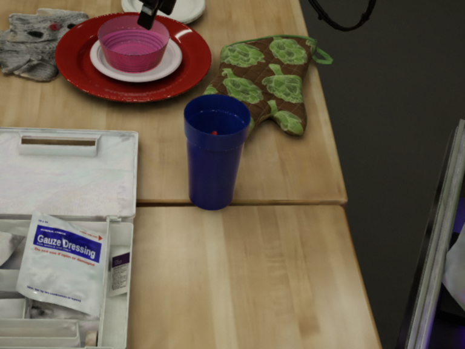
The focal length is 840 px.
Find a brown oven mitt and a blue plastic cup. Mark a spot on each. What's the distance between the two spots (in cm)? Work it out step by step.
Brown oven mitt: at (243, 73), depth: about 138.4 cm
Blue plastic cup: at (206, 178), depth: about 113.4 cm
Offset across the image: about 18.0 cm
Depth offset = 138.4 - 113.4 = 25.0 cm
Total distance = sqrt(offset across the image^2 + depth offset^2) = sqrt(18.0^2 + 25.0^2) = 30.8 cm
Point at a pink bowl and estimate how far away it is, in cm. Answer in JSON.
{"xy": [125, 49], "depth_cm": 143.6}
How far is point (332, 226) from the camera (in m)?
1.180
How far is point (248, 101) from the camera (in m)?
1.325
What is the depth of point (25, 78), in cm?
137.3
